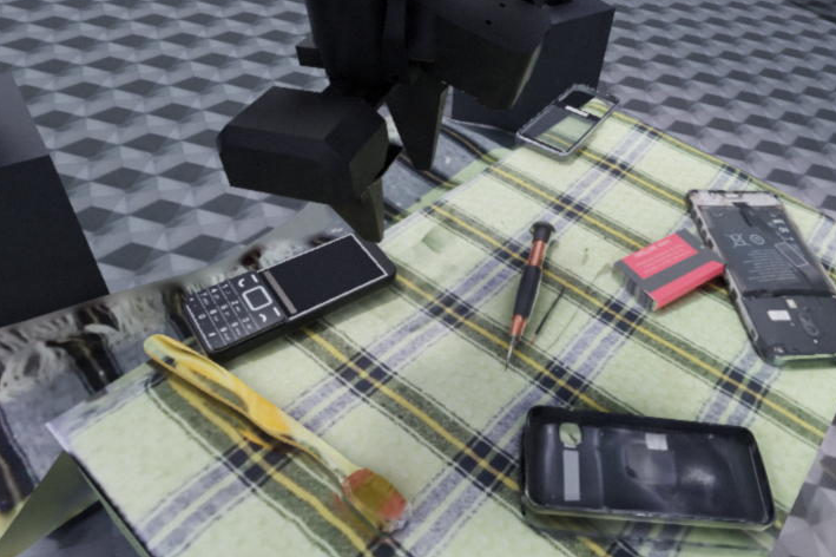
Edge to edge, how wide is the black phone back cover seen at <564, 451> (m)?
0.056 meters
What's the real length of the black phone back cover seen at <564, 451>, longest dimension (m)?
0.127 meters
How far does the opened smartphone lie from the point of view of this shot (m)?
0.447 meters
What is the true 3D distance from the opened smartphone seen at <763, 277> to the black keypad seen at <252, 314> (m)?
0.335 meters
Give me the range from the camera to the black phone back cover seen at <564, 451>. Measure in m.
0.338 meters
